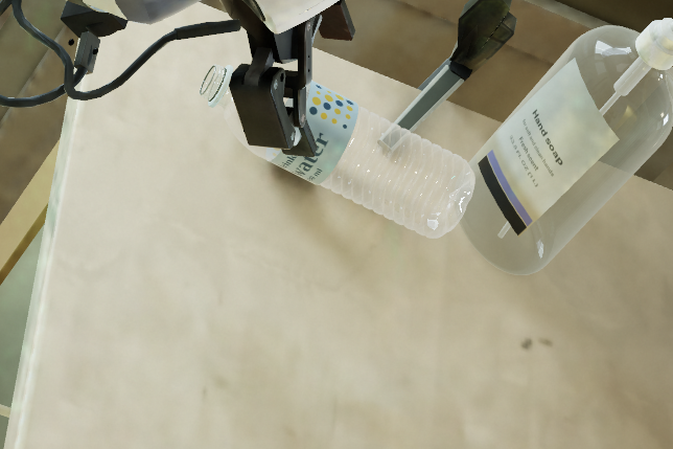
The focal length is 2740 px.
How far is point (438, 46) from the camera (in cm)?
245.2
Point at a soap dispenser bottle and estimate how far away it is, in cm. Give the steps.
Position in the image: (527, 183)
Opposite edges: (518, 105), (614, 194)
Size in pixels = sqrt((614 - 518)^2 + (194 - 105)^2) = 131 px
Actual size: about 8.9 cm
Distance = focal length * actual size / size in pixels = 2740 * 8.9 / 131 = 186.2 cm
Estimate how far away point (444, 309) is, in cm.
185.4
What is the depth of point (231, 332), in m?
1.759
